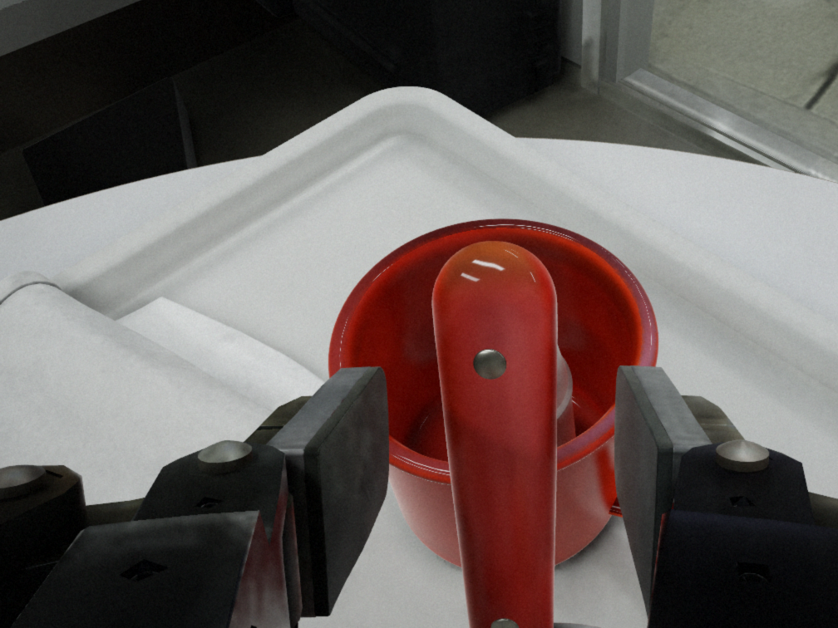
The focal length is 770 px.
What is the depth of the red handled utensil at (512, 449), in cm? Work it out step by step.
Real size ≈ 1.7 cm
Edge pixels: (448, 455), (556, 445)
Size in the image = √((556 − 448)² + (455 − 445)²) = 108 px
Distance = focal length × real size ÷ size in the image = 770 × 1.7 ÷ 108 = 12.1 cm
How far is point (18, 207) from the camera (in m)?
1.50
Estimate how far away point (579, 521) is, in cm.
23.0
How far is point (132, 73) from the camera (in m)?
1.80
